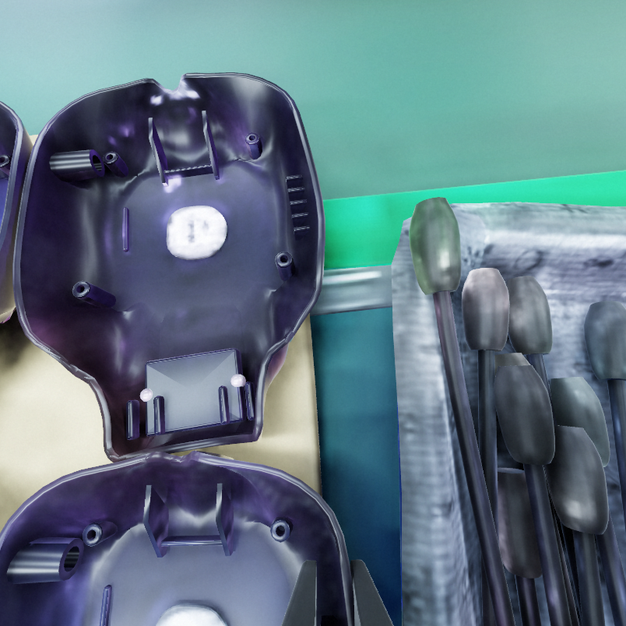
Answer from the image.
As far as I can tell, the point at <210, 432> is 10.8 centimetres from the camera.
In the real scene, the black plastic shell located at <212, 180> and the dark rod located at <575, 511> are separated by 15.8 centimetres, point to point.
From the lens, the dark rod located at <575, 511> is about 9.8 centimetres away.
Comparing the point at <615, 356> and the black plastic shell located at <212, 180>, the more distant object is the black plastic shell located at <212, 180>.
The distance from the camera to the point at <360, 145> is 18.9 centimetres.
From where the picture was taken, the point at <41, 36> is about 21.6 centimetres away.
Relative to the camera, the point at <483, 574> sits at a depth of 10.4 centimetres.
The picture puts the point at <165, 467> at a depth of 10.3 centimetres.
